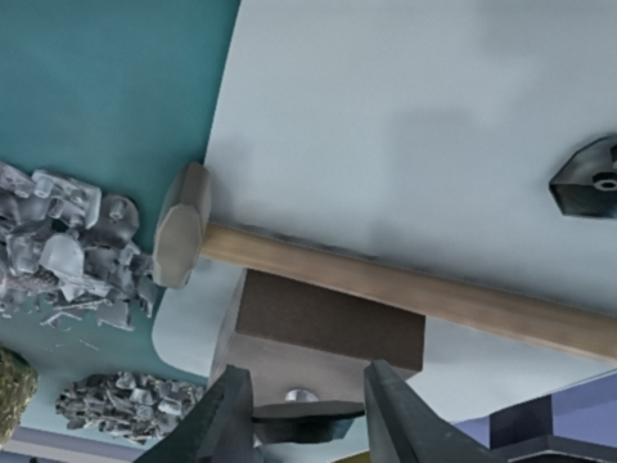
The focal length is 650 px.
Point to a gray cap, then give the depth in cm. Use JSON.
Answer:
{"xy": [190, 389], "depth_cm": 50.7}

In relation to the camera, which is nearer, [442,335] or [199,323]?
[442,335]

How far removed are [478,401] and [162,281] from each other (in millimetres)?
247

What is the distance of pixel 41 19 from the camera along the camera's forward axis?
0.172 metres

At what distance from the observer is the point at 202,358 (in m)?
0.431

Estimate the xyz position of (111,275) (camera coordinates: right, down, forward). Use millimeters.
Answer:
(-92, 21, 302)

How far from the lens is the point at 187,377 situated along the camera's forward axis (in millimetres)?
495

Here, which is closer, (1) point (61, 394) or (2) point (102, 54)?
(2) point (102, 54)

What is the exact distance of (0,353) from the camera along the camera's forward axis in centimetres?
47.6

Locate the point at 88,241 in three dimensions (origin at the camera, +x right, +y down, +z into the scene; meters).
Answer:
(-0.092, 0.004, 0.270)

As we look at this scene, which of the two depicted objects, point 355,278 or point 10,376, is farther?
point 10,376

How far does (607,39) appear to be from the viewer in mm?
149

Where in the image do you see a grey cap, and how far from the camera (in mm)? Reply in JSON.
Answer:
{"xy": [9, 211], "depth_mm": 255}

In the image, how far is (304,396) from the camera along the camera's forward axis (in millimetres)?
309

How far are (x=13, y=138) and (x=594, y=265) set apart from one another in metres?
0.215

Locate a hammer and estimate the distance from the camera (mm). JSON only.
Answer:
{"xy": [174, 257], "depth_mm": 249}

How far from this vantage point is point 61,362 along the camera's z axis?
508 millimetres

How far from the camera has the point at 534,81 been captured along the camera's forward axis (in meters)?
0.164

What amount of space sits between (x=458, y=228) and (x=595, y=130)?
0.220 ft
